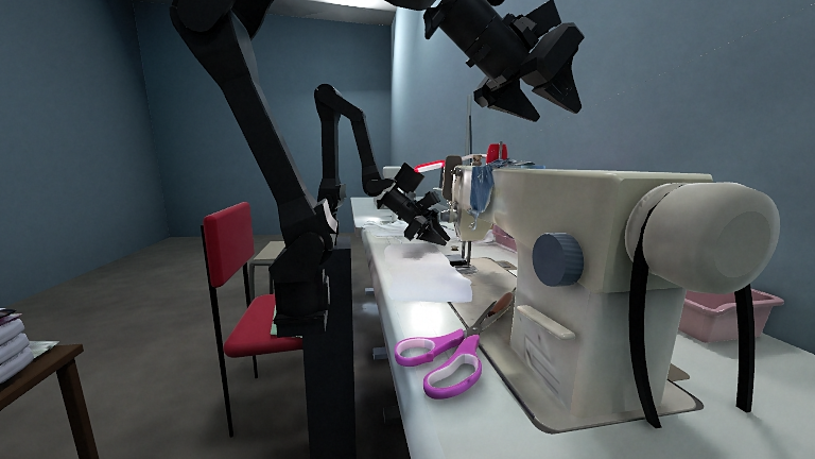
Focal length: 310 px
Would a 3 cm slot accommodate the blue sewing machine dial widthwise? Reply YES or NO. NO
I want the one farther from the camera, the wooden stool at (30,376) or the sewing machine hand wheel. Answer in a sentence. The wooden stool is further.
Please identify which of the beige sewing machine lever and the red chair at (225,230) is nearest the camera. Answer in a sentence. The nearer one is the beige sewing machine lever.
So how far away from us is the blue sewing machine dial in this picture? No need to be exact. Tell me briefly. About 27 cm from the camera.
